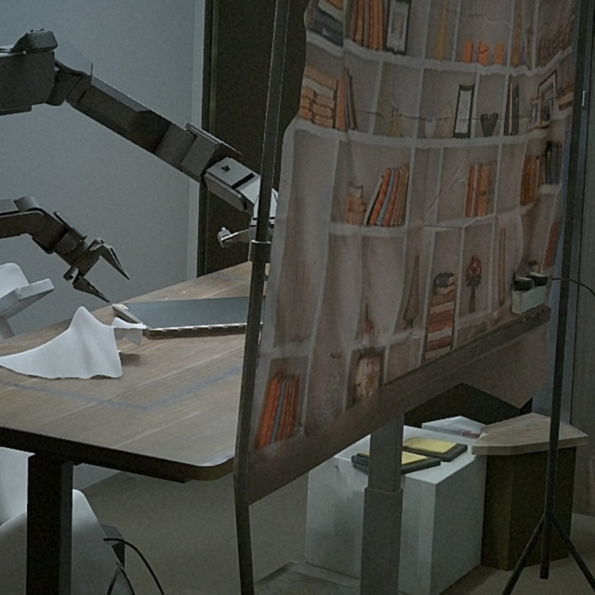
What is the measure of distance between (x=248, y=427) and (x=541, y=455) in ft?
7.312

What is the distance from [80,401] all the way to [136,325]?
1.090 feet

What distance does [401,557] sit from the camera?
16.759 ft

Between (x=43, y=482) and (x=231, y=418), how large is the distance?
0.337 metres

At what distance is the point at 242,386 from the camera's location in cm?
319.0

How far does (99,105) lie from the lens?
449.6 cm

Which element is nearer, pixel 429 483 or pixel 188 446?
pixel 188 446

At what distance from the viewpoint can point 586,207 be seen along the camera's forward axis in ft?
18.487

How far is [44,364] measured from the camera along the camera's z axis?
145.56 inches

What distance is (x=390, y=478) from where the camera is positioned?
183.50 inches

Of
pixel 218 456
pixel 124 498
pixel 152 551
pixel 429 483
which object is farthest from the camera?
pixel 124 498

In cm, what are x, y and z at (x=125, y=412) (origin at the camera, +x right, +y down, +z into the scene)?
(-29.3, 19.5, 346.6)

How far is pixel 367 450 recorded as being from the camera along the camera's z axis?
525.6cm

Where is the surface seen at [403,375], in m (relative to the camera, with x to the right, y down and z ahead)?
(0.198, 0.144, 3.801)

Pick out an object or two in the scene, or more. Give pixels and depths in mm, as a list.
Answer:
- laptop [186,323]: 4040 mm
- white cloth [79,341]: 3742 mm

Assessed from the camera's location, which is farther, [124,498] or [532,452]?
[124,498]

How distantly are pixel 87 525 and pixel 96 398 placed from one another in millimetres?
799

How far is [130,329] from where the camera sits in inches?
149.59
